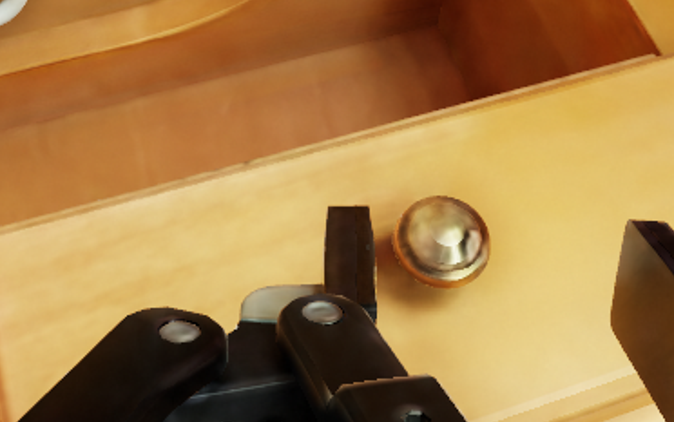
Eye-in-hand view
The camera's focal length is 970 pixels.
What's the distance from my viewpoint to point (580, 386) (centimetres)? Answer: 21.6 centimetres.
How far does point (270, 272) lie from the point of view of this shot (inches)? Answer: 8.8 inches.
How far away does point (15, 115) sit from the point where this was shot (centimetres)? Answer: 41.2 centimetres.
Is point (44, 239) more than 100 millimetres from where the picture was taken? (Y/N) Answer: Y.
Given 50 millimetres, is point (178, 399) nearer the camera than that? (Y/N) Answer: N.
